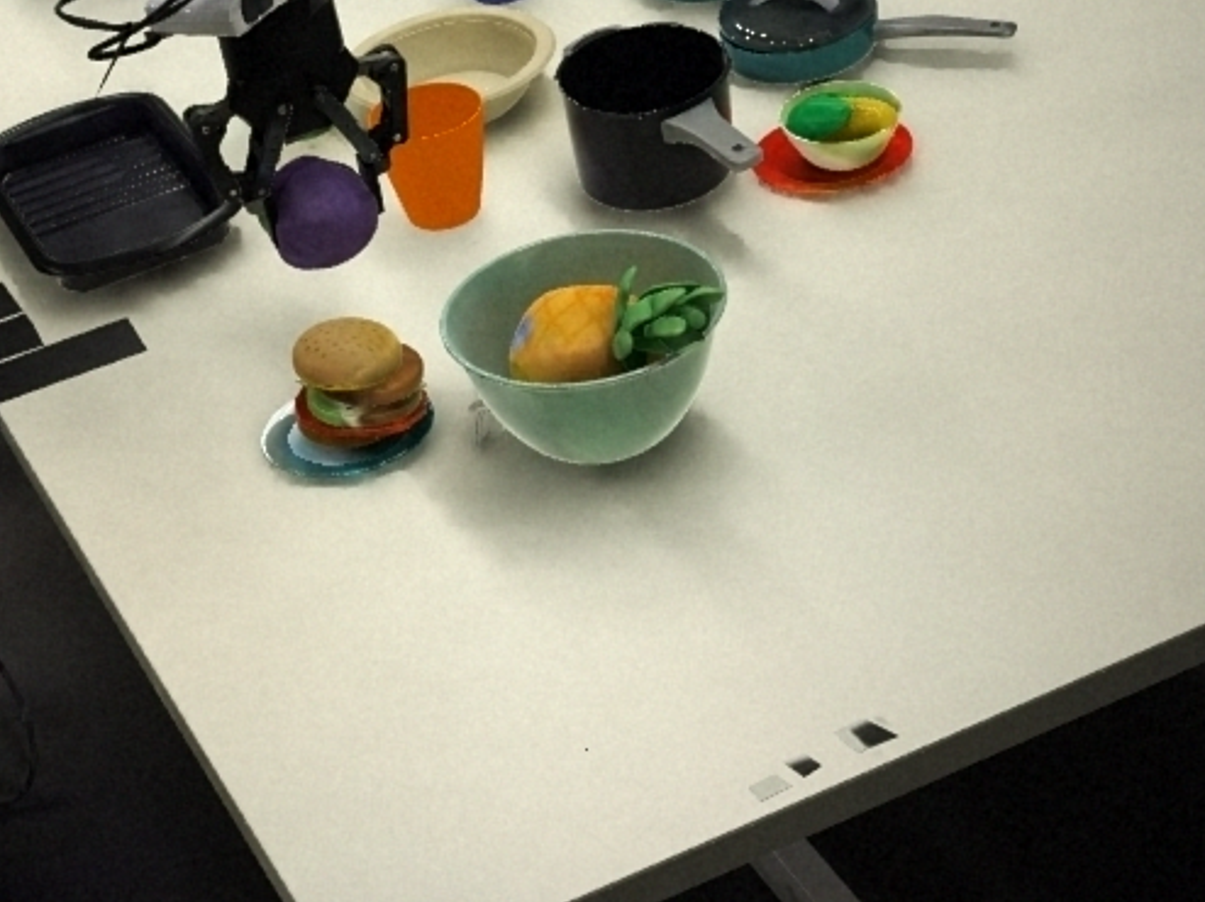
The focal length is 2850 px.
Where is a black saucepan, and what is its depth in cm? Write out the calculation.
Position in the image: (630, 149)
Edges: (571, 140), (729, 87)
Apparent span = sqrt((729 - 571)**2 + (140 - 87)**2) = 167 px
Real span ~ 10.9 cm
Depth = focal length * real span / apparent span = 2850 * 10.9 / 167 = 186.0 cm
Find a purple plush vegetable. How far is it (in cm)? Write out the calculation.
Position in the image: (330, 223)
Edges: (321, 159), (330, 267)
Apparent span = sqrt((330 - 321)**2 + (267 - 159)**2) = 108 px
Real span ~ 7.0 cm
Depth = focal length * real span / apparent span = 2850 * 7.0 / 108 = 184.7 cm
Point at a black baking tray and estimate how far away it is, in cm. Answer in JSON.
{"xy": [79, 201], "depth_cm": 206.2}
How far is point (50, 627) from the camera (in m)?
2.972
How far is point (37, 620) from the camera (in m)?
2.987
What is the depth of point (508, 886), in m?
1.393
